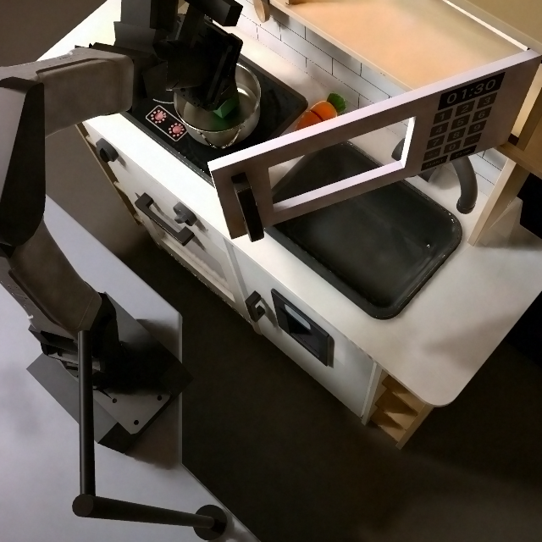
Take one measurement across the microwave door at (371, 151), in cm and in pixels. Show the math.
True size ≈ 27.0 cm
Edges: (220, 205), (525, 98)
Size in pixels = √((525 − 220)² + (205 − 98)²) = 323 px
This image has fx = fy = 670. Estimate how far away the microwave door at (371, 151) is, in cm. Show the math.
Distance from the camera = focal length × true size ÷ size in pixels = 670 × 27.0 ÷ 323 = 56.0 cm
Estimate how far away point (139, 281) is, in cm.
101.4
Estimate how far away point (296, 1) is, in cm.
70.5
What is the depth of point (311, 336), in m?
1.11
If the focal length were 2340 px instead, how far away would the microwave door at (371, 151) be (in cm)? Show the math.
Distance from the camera = focal length × true size ÷ size in pixels = 2340 × 27.0 ÷ 323 = 195.6 cm
